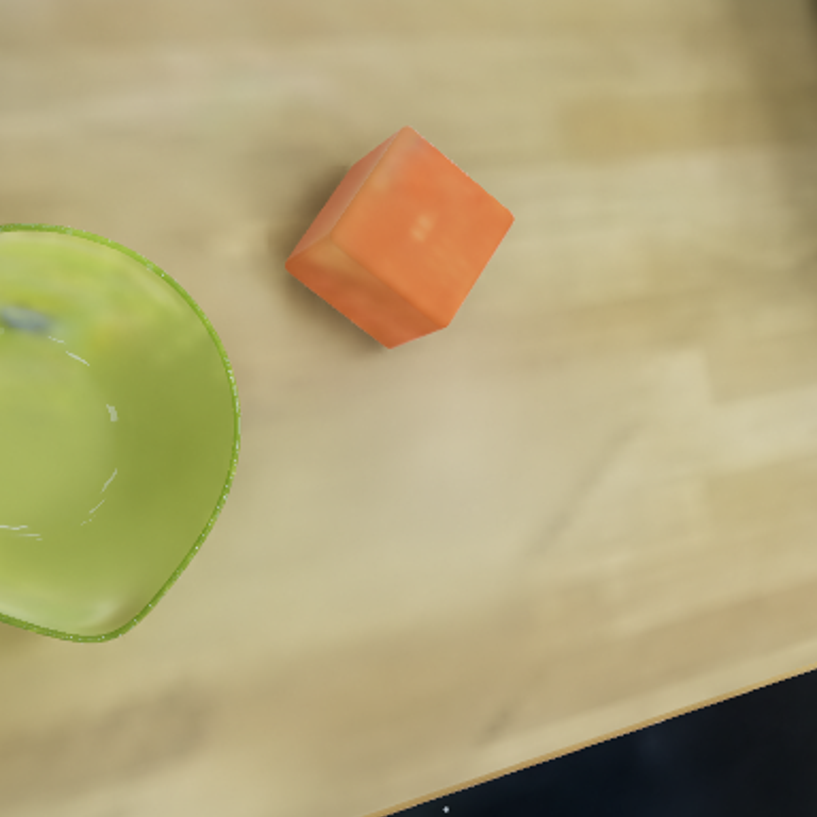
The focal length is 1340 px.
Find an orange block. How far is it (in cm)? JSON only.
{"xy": [360, 249], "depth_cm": 44.1}
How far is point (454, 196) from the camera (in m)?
0.459
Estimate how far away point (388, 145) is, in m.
0.453
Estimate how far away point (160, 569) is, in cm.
40.5
